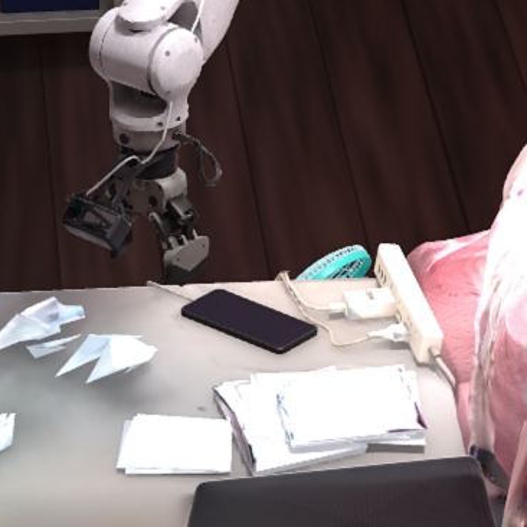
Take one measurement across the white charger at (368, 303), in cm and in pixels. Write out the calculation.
Actual span ≈ 5.5 cm
Endpoints: (345, 306), (394, 301)
Apparent span = √((394 - 345)² + (306 - 301)²) = 49 px
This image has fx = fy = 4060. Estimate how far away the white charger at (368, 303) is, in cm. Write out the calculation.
Depth = focal length · actual span / apparent span = 4060 · 5.5 / 49 = 455.7 cm
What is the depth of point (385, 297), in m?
4.548
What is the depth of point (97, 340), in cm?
444.4
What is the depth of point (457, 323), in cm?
451.1
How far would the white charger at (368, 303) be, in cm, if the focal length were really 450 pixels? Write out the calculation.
Depth = focal length · actual span / apparent span = 450 · 5.5 / 49 = 50.5 cm
